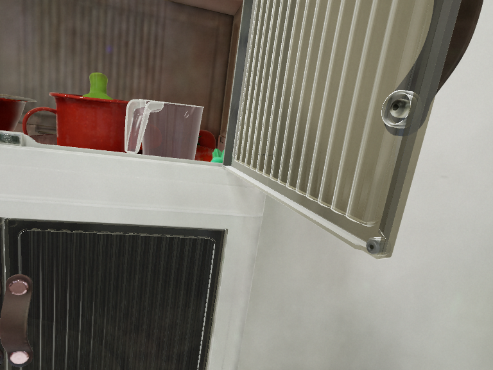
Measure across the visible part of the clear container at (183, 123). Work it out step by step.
Physical size ~ 9.3 cm
Opposite edges: (125, 125), (198, 133)
Size in the image = sqrt((198 - 125)**2 + (133 - 125)**2) = 73 px
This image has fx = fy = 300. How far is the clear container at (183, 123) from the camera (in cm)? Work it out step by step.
Distance = focal length * physical size / size in the image = 300 * 9.3 / 73 = 38.2 cm
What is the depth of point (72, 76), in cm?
49.7
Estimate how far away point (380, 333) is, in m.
0.63
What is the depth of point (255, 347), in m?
0.68
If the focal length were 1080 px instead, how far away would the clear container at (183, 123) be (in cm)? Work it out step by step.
Distance = focal length * physical size / size in the image = 1080 * 9.3 / 73 = 137.6 cm
